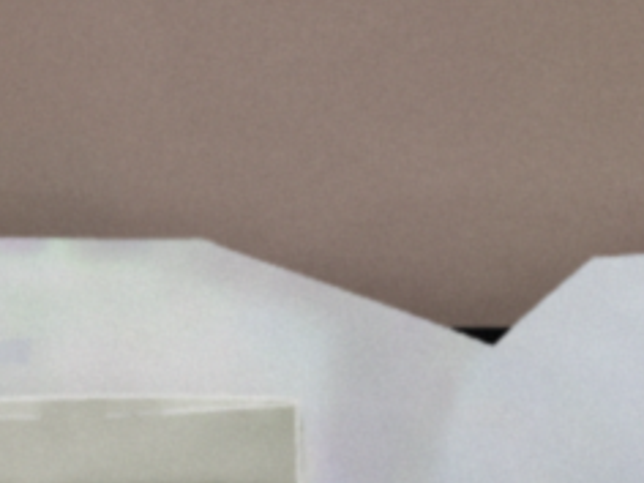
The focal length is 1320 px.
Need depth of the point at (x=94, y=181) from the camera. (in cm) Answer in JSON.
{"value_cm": 29.4}

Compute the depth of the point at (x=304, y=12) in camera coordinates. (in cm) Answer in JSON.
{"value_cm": 30.5}

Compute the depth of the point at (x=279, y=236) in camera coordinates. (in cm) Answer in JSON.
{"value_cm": 28.6}

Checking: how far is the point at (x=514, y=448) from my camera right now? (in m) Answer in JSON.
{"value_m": 0.232}

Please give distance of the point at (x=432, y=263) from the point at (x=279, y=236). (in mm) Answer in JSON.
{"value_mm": 33}

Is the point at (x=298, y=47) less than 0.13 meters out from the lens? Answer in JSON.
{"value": false}

